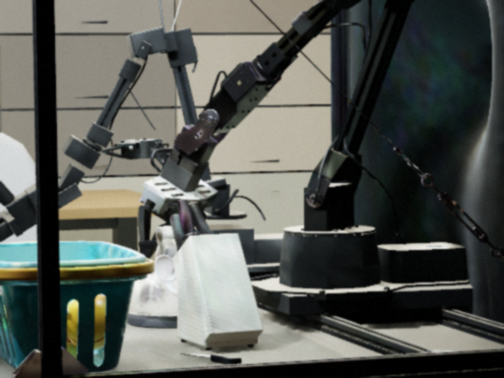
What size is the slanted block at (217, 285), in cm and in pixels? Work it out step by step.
True size ≈ 14.3 cm
Edges: (214, 234), (221, 346)
Apparent size = √((221 - 214)² + (346 - 234)²) = 112 px
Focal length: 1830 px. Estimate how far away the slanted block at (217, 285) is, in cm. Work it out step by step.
Depth = focal length × true size / apparent size = 1830 × 14.3 / 112 = 233.7 cm
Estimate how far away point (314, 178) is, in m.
2.40
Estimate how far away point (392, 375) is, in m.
2.02
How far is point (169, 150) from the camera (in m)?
2.53
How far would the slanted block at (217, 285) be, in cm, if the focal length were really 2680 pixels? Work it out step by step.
Depth = focal length × true size / apparent size = 2680 × 14.3 / 112 = 342.2 cm
